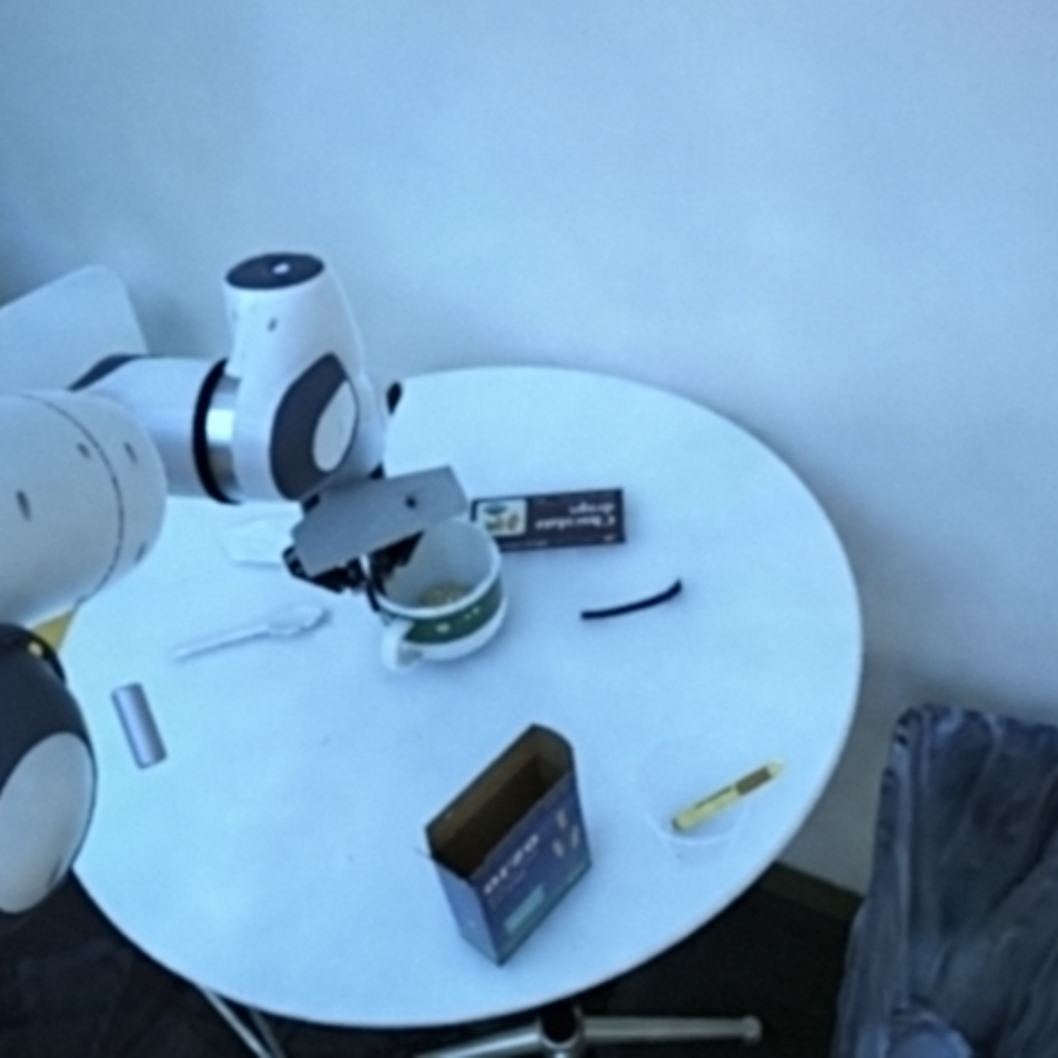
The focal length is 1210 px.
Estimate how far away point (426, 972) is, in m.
0.903
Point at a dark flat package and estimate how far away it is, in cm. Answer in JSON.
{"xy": [606, 515], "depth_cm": 119.8}
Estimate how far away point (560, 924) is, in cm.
91.9
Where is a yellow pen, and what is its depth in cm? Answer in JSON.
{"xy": [764, 778], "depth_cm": 88.2}
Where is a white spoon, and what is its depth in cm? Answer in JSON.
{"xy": [277, 624], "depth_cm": 115.7}
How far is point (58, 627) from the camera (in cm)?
161.1
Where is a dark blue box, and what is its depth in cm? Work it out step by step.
Location: (522, 798)
Endpoints: (450, 909), (577, 781)
Size in pixels = sqrt((577 - 450)^2 + (909 - 781)^2) = 180 px
Real size ≈ 13.3 cm
Distance from the camera = focal length * real size / size in pixels = 1210 * 13.3 / 180 = 89.4 cm
